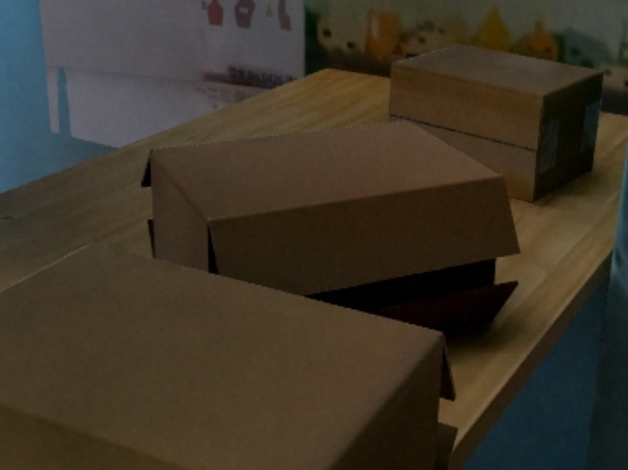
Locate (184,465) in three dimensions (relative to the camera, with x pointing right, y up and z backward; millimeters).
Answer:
(-39, -71, -308)

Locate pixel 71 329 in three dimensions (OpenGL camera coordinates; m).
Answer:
(-0.092, -0.036, -0.384)

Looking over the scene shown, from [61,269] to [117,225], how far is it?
0.29m

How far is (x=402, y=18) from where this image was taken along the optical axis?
1094 millimetres

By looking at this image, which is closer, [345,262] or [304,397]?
[304,397]

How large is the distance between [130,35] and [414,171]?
2.713ft

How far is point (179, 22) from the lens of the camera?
1.25m

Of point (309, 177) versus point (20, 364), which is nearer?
point (20, 364)

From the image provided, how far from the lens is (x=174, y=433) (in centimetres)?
32.3

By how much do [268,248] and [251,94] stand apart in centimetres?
76.4

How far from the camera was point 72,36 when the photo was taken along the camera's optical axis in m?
1.35

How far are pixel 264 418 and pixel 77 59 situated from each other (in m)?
1.11

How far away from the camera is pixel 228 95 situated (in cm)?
125.6

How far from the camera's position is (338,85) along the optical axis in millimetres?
1090

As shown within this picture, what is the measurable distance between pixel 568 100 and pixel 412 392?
0.47 m

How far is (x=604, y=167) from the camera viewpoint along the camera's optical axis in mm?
851

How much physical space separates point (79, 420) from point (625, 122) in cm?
77.9

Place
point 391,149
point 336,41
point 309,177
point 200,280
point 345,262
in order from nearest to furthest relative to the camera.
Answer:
1. point 200,280
2. point 345,262
3. point 309,177
4. point 391,149
5. point 336,41

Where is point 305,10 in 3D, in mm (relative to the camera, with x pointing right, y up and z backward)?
(-10, 266, -1154)

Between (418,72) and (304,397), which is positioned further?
(418,72)

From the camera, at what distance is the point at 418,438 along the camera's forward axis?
380 mm

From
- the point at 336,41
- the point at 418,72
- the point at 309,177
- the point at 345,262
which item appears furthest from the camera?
the point at 336,41

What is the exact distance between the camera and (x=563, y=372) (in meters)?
1.15
